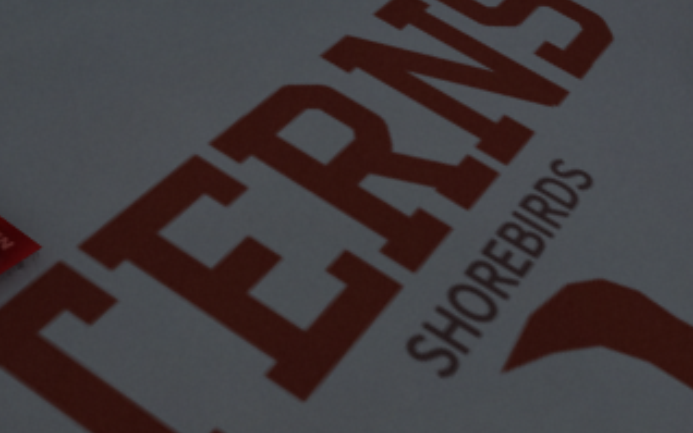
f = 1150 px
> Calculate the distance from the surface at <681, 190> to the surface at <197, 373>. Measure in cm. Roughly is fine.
15
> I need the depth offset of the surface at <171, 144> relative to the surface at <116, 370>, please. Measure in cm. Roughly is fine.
5
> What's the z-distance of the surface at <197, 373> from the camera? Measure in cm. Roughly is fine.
24
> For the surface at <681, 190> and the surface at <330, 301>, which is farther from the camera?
surface at <681, 190>
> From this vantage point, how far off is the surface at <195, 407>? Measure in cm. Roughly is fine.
24
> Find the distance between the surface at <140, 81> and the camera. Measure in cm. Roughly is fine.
30
